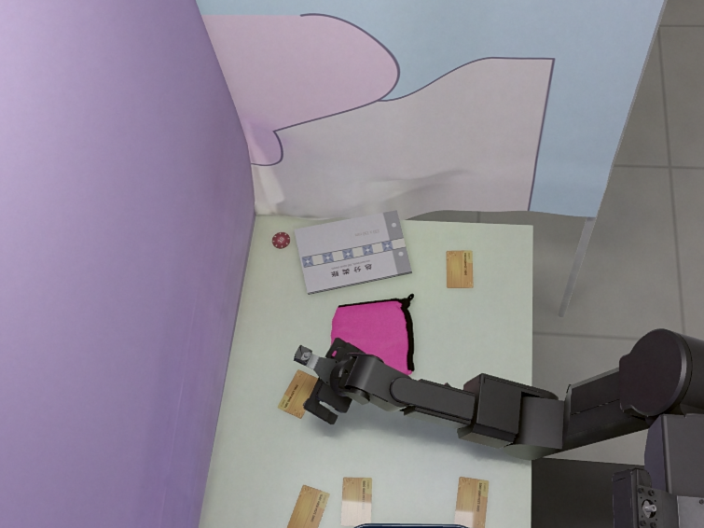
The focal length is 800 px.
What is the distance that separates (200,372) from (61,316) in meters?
0.504

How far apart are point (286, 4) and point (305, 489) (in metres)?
0.855

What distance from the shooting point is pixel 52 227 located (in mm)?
772

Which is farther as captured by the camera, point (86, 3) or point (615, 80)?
point (615, 80)

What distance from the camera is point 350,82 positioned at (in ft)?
4.401

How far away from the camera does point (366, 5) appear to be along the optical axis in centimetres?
118.0

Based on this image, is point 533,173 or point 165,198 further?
point 533,173

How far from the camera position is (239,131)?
4.815 feet

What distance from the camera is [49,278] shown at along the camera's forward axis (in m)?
0.765

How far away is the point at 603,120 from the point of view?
152.3 centimetres

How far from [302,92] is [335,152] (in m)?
0.180

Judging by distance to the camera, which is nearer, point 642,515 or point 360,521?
point 642,515

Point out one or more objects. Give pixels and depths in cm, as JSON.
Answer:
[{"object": "wood-patterned credit card", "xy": [466, 517], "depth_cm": 142.9}, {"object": "light grey rectangular slab", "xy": [340, 241], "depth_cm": 170.6}]

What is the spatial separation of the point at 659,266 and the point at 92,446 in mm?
1982

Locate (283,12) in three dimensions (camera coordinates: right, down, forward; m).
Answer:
(-0.103, -0.381, 1.213)

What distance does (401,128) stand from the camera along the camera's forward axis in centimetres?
145.2

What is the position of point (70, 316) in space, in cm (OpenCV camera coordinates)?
(-28.3, 5.3, 80.5)

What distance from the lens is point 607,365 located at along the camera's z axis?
7.514 ft
